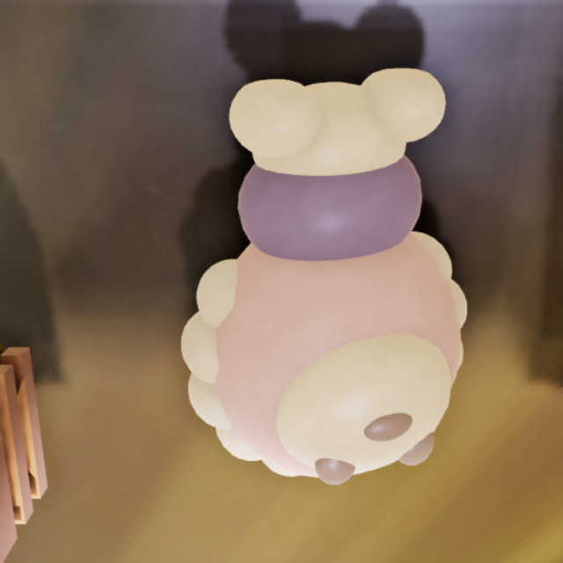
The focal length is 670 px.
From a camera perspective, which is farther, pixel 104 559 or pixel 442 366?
pixel 104 559

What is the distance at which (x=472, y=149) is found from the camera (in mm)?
66

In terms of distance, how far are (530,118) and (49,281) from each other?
0.05m

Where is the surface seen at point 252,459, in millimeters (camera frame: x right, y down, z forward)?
(-3, 18, 67)

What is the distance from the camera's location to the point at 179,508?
0.314 ft

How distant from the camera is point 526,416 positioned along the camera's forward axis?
85 mm

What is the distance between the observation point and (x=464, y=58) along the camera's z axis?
6.2cm

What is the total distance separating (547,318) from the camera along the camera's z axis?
0.08 metres

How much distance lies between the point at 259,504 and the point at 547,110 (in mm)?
64

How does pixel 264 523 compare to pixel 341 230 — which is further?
pixel 264 523

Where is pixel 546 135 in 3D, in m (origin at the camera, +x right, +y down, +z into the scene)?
(0.026, -0.014, 0.065)

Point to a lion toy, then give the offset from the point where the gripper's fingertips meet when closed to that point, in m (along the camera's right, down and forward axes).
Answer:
(336, 383), offset (0.001, -0.005, -0.013)

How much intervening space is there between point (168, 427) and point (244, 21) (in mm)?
52

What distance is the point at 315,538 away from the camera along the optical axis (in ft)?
0.32

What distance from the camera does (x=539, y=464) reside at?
3.52 inches

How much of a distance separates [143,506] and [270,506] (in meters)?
0.02

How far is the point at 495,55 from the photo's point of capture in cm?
6.1

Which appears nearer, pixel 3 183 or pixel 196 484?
pixel 3 183
